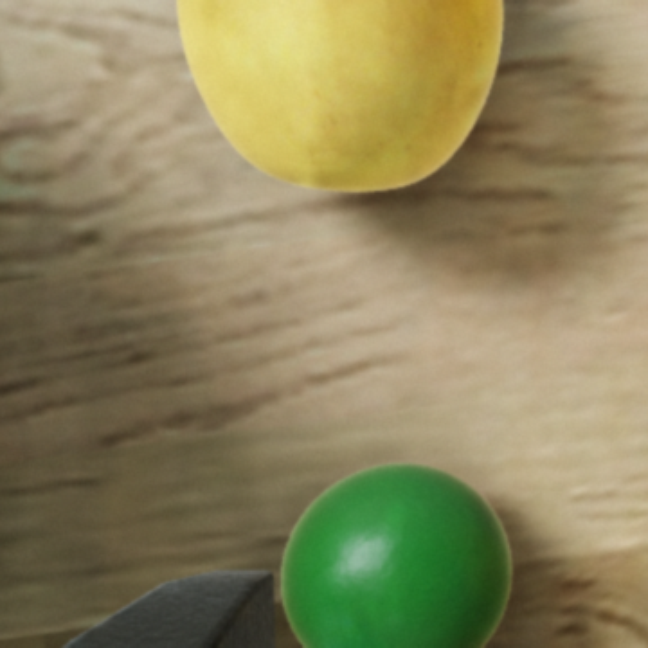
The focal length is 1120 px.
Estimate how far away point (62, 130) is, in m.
0.31
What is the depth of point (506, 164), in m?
0.31
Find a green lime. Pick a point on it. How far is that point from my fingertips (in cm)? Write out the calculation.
Where the fingertips would meet: at (500, 613), depth ~ 18.6 cm
Green lime: at (366, 551), depth ~ 26.5 cm
Forward = object depth - fingertip depth = 26.5 - 18.6 = 7.9 cm
Right of the fingertips ~ -3.1 cm
Down from the fingertips ~ 0.6 cm
Distance = sqrt(forward**2 + right**2 + down**2) = sqrt(7.9**2 + (-3.1)**2 + 0.6**2) = 8.5 cm
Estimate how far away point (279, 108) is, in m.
0.24
